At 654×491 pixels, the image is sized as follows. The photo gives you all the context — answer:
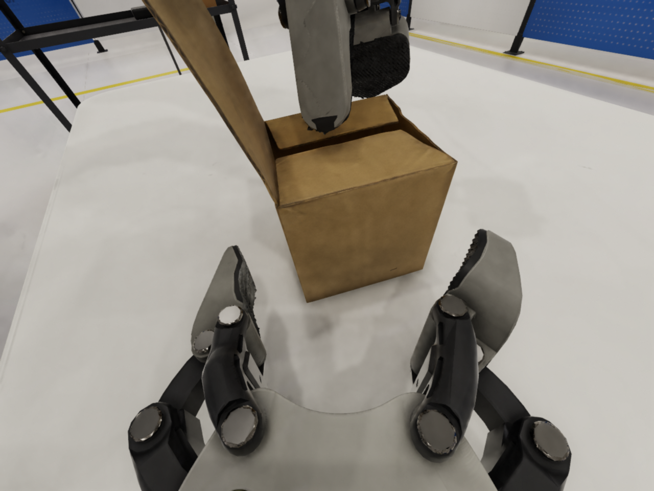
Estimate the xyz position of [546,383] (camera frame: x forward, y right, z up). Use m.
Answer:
(0.127, 0.107, -0.067)

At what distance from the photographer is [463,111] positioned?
12.57 inches

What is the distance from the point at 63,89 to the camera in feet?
3.927

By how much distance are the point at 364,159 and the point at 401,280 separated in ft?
0.283

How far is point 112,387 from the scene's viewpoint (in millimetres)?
139

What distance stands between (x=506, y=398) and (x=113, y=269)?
242 millimetres

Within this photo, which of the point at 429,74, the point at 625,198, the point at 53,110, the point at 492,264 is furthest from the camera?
the point at 53,110

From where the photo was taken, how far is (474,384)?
60 mm

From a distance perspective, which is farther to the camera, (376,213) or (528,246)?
(528,246)

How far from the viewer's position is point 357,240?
13.1cm

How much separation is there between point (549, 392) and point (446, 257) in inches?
3.38

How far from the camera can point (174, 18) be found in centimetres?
6.7

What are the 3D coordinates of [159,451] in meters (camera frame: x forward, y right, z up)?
(0.065, -0.042, -0.051)

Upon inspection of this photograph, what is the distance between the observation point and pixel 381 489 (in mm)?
54

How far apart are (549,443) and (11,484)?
0.209m

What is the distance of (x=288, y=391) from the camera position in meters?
0.132

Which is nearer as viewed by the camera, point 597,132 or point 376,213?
point 376,213

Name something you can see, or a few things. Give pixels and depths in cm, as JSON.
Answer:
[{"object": "rack", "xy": [106, 23], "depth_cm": 110.4}]
